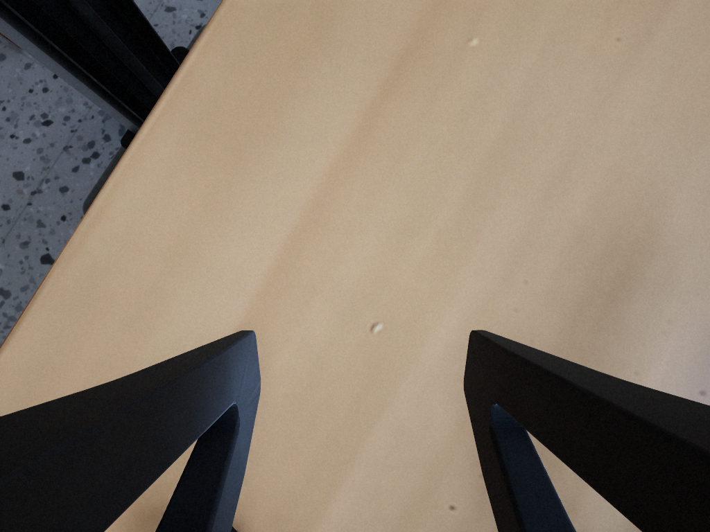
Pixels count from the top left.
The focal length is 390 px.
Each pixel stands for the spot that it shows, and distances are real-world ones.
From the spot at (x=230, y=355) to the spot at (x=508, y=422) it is 47 millimetres.
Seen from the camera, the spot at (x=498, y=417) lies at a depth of 65 millimetres.
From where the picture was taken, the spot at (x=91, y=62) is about 378 millimetres away.
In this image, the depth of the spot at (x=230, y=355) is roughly 61 millimetres.
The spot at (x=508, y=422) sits 65 millimetres from the camera.
